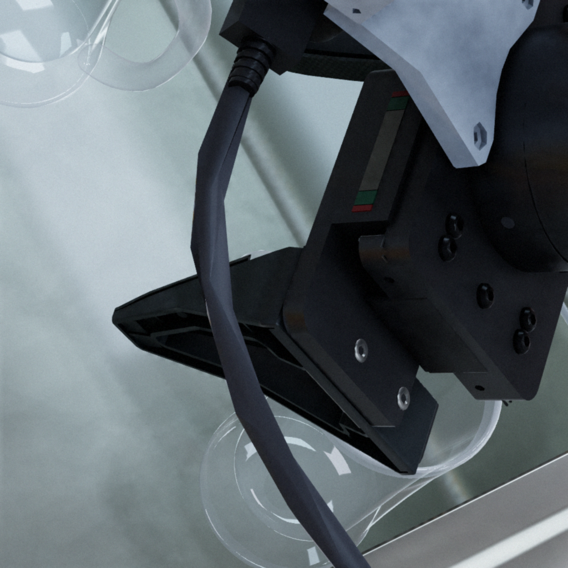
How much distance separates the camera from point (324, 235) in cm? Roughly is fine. 48
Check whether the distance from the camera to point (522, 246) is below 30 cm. No.
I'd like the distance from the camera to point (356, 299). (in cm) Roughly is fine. 49
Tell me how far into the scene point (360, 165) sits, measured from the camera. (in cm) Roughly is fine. 49
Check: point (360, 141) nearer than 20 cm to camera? No.
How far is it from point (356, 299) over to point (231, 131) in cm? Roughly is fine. 6
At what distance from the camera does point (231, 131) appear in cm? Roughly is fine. 44
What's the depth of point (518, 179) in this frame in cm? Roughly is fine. 48
